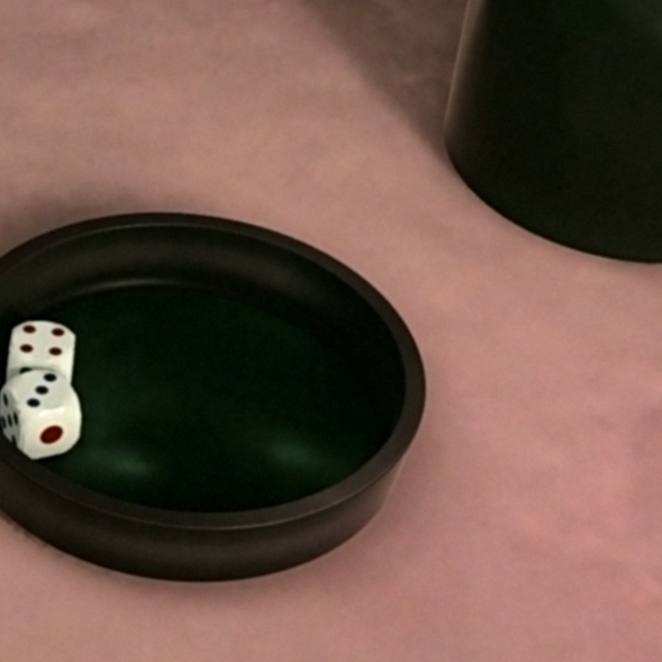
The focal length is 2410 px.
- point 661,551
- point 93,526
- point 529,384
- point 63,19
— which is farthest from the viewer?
point 63,19

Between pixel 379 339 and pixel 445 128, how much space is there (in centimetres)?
8.6

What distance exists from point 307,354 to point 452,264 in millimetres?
46

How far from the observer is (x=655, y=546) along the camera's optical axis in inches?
16.57

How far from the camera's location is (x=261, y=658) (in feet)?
1.276

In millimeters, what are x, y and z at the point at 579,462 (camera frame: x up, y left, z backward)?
(-24, -45, -435)

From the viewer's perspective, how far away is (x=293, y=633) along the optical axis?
1.292 ft

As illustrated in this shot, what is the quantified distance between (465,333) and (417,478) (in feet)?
0.141

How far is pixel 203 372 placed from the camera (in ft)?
1.422

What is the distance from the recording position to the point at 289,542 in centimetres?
39.3

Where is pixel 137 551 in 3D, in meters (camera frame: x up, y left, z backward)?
(-0.036, 0.031, -0.389)

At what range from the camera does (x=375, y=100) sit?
51.6 centimetres

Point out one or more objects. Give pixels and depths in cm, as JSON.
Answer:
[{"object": "black dice shaker", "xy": [652, 18], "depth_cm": 45.0}, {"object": "white die", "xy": [50, 429], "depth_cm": 40.8}]

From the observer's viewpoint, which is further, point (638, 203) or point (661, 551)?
point (638, 203)

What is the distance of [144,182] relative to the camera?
0.481 m

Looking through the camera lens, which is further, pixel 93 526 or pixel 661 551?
pixel 661 551

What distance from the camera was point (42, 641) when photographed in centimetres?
38.4

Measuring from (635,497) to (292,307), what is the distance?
2.87 inches
